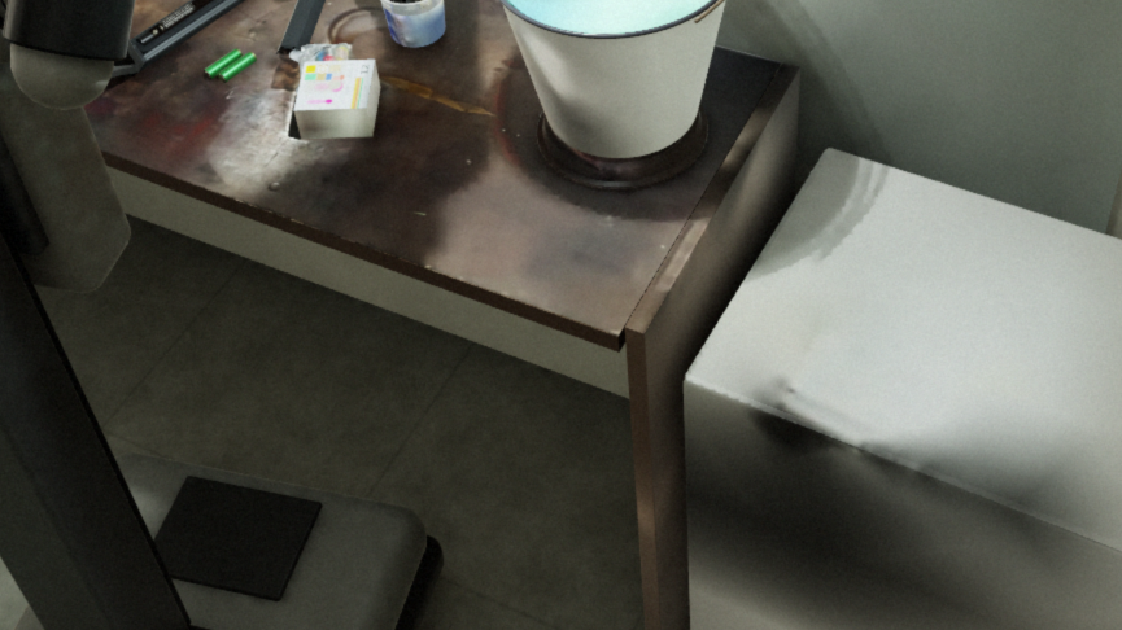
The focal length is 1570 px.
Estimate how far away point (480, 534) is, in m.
2.268
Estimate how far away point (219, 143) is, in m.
1.768
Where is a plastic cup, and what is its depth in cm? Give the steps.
Pixel: (404, 26)
Endpoints: (382, 4), (443, 4)
Apparent size = 443 − 382 = 61 px
Physical size ≈ 7.1 cm
Depth = focal length × physical size / apparent size = 1570 × 7.1 / 61 = 182.7 cm
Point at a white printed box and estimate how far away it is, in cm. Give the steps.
Pixel: (354, 97)
Endpoints: (295, 99), (378, 99)
Apparent size = 378 − 295 = 83 px
Physical size ≈ 9.5 cm
Depth = focal length × physical size / apparent size = 1570 × 9.5 / 83 = 179.7 cm
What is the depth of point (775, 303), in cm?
167.4
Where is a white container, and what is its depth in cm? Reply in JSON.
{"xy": [634, 139], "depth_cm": 162.3}
